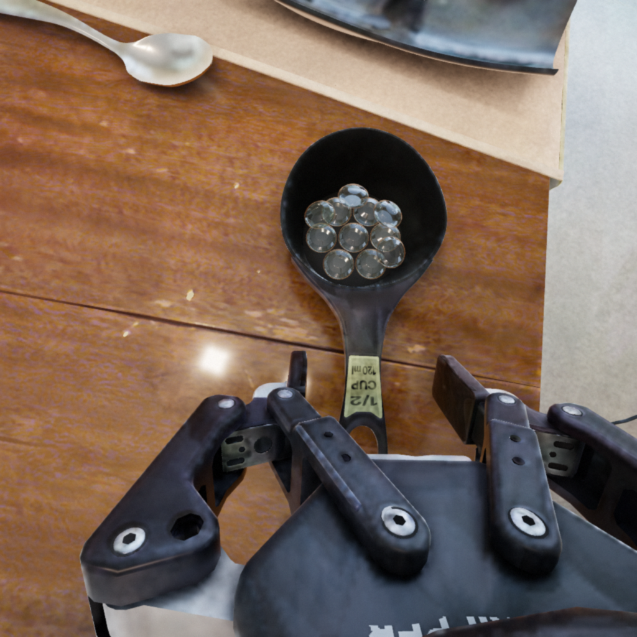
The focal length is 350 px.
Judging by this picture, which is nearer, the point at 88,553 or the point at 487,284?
the point at 88,553

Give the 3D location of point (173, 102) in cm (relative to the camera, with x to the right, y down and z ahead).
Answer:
(-9.1, -13.6, 22.3)

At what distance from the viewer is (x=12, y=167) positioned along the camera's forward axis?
0.688ft

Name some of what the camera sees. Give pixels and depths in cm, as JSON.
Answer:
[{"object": "glass pebble", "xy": [323, 237], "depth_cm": 20.0}, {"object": "metal spoon", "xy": [177, 66], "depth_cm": 22.4}]

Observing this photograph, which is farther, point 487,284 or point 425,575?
point 487,284

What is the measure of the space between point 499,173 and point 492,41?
0.262 ft

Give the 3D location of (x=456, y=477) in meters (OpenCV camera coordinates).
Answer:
(0.034, 0.039, 0.087)

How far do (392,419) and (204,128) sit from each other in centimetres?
20.7

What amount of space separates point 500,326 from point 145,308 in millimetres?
202

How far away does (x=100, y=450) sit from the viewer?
0.18 metres

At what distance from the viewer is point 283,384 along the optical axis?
133 mm

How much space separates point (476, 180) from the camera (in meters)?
0.22

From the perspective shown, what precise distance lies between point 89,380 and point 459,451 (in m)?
0.20

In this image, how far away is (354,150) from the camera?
190 mm

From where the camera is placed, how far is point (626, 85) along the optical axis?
118.2 centimetres

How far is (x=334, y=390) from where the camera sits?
19.4 centimetres

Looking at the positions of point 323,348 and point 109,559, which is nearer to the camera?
point 109,559

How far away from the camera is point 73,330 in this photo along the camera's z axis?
0.19 m
